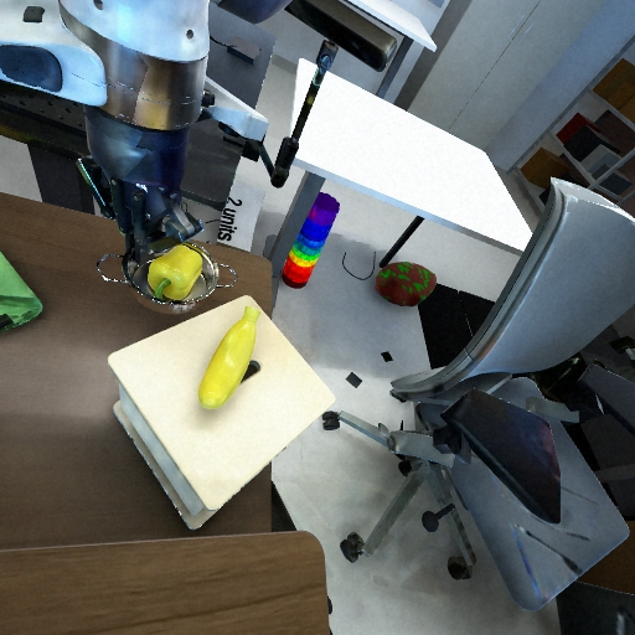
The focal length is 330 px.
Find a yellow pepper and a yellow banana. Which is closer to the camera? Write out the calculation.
Yellow pepper: pixel (185, 267), depth ≈ 36.2 cm
Yellow banana: pixel (228, 349), depth ≈ 28.4 cm
Comparison: 28.4 < 36.2
Answer: yellow banana
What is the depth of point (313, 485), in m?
1.067
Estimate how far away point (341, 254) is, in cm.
178.9
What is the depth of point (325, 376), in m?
1.317
